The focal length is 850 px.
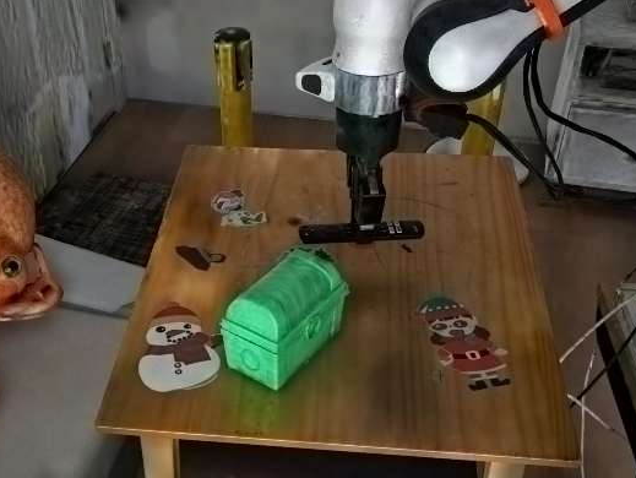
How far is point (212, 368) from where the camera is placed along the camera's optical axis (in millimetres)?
948

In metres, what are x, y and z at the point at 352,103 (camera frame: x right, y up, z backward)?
(0.036, 0.146, -0.961)

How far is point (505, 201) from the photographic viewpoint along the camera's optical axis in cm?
124.8

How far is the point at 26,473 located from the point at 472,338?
2.874 ft

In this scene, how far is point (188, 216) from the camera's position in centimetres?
119.9

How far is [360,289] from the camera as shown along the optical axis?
107.4cm

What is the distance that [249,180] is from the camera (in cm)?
128.0

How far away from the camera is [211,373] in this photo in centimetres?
94.2

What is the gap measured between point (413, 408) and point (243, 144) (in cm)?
93.8

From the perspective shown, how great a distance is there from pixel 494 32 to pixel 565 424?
399 mm

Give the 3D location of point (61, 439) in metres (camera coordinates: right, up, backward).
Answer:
(-0.473, -0.369, -1.516)

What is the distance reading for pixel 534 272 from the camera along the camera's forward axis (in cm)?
111.2

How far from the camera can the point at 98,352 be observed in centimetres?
171.8
